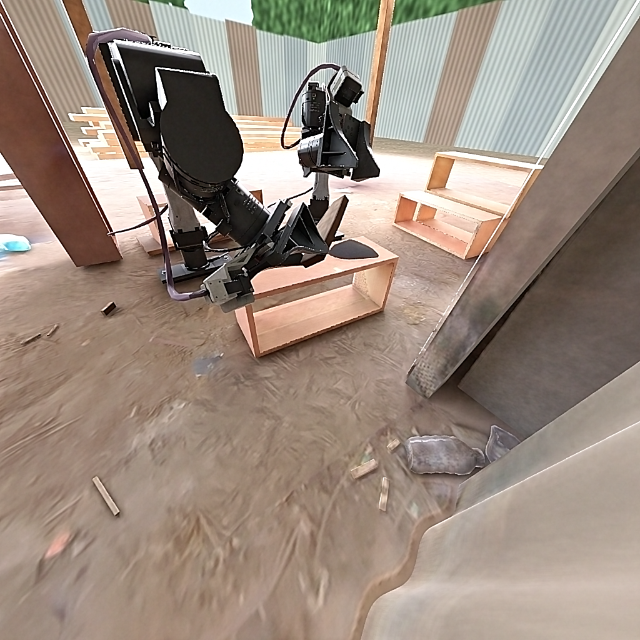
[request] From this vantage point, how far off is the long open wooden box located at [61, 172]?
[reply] Looks like 54.8 cm.
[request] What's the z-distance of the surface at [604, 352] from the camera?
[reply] That's 27.4 cm.
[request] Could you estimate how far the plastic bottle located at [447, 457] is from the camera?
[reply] That's 33.0 cm.
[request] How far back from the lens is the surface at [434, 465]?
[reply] That's 32.9 cm.
